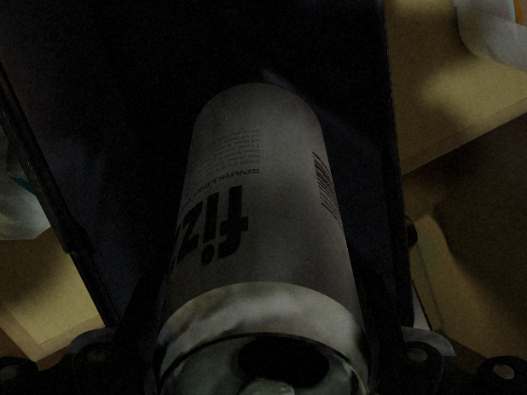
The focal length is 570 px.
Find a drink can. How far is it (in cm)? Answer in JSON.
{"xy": [243, 324], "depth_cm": 13.2}
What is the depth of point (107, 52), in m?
0.531
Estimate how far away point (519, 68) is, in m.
0.557
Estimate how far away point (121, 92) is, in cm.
55.2
